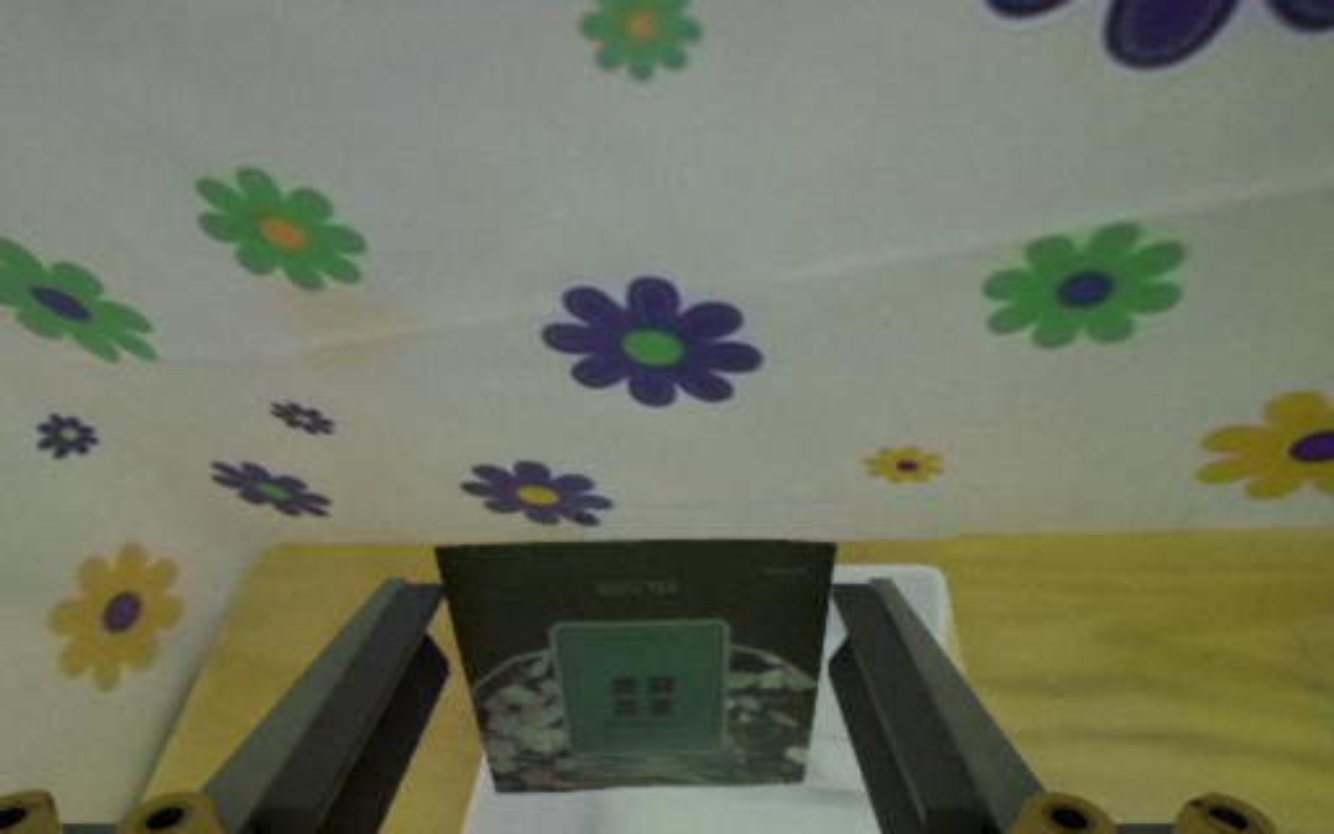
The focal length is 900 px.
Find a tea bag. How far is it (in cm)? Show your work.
Location: (676, 642)
Edges: (463, 669), (823, 659)
Size in pixels = √((823 − 463)² + (669 − 659)²) = 360 px
True size ≈ 7.9 cm
Distance = focal length × true size / size in pixels = 900 × 7.9 / 360 = 19.8 cm
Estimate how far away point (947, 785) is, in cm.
11.9
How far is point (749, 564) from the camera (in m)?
0.178
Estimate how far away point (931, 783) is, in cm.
11.9
